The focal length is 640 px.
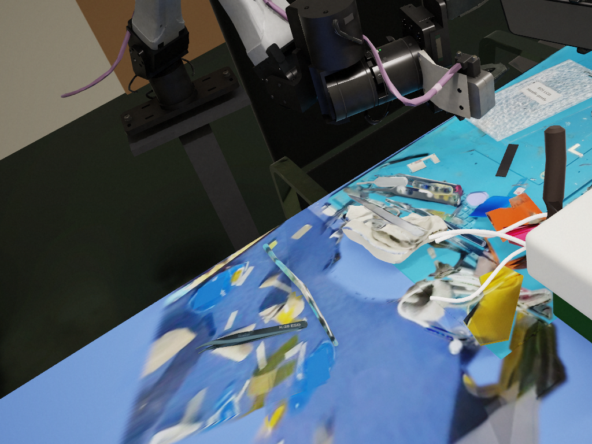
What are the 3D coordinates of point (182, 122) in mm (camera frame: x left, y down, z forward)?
(187, -164, 1045)

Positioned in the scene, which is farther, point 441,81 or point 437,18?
point 437,18

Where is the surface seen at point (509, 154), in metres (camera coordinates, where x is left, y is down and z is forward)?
(-0.258, -0.082, 0.766)

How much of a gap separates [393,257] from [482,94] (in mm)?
186

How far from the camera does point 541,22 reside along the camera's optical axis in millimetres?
760

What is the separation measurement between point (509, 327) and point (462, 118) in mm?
245

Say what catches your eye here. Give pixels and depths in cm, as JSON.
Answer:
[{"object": "off-white rag", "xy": [400, 248], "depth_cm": 67.0}, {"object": "steel scalpel", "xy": [379, 209], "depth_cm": 73.7}]

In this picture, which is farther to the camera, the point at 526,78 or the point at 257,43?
the point at 526,78

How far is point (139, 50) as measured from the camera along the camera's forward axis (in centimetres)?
93.2

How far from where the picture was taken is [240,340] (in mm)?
671

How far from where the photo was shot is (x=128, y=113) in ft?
3.455

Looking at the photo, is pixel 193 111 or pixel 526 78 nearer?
pixel 526 78

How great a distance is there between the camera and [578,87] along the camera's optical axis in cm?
81.3

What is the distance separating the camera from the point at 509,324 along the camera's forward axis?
572mm

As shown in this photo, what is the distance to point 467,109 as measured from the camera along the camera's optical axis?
0.625m

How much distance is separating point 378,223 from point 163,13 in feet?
1.368

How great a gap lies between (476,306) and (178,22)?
22.88 inches

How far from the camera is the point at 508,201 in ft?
2.304
